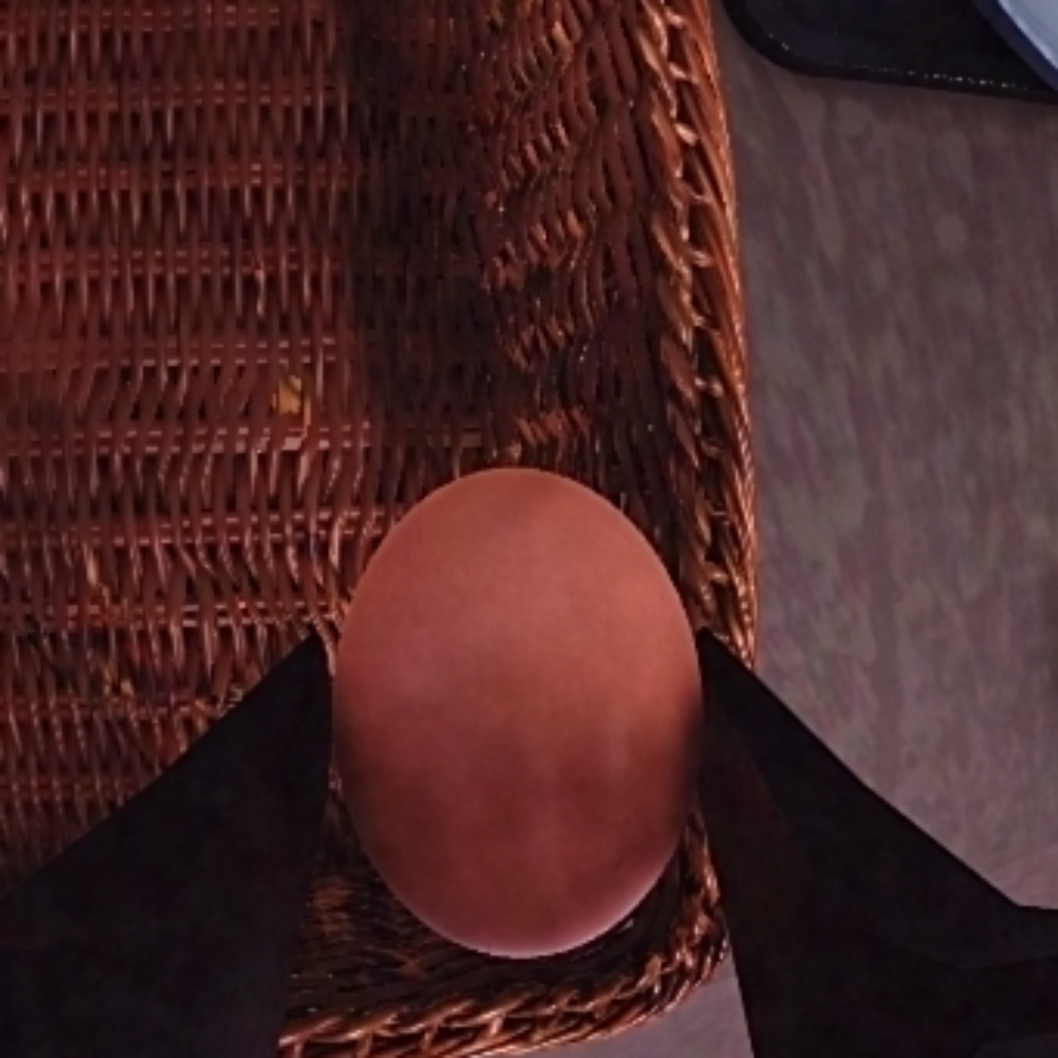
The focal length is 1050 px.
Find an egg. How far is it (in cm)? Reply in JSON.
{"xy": [584, 727], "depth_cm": 10.3}
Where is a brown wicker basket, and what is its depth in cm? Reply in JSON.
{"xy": [228, 234], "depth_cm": 21.2}
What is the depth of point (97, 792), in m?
0.203
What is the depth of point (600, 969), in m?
0.184
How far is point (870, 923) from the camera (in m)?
0.079
